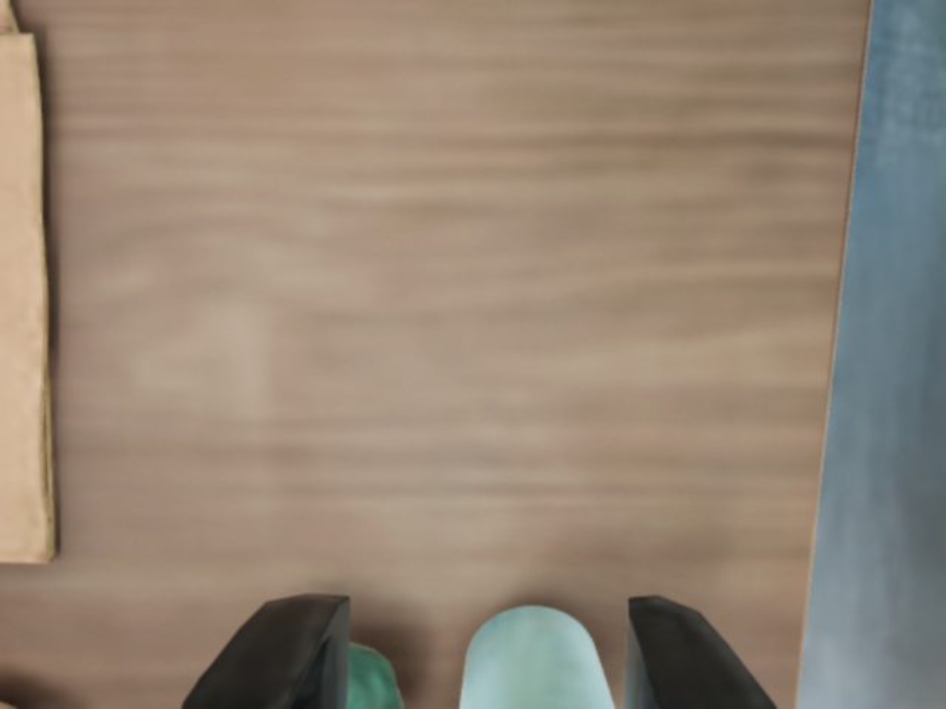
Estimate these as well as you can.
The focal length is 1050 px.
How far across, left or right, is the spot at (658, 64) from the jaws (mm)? 45 mm to the right
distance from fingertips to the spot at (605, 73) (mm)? 149 mm
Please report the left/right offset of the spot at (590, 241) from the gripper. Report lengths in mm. 29 mm to the right
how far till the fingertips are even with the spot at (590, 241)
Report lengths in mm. 109 mm
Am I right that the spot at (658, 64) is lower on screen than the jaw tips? no
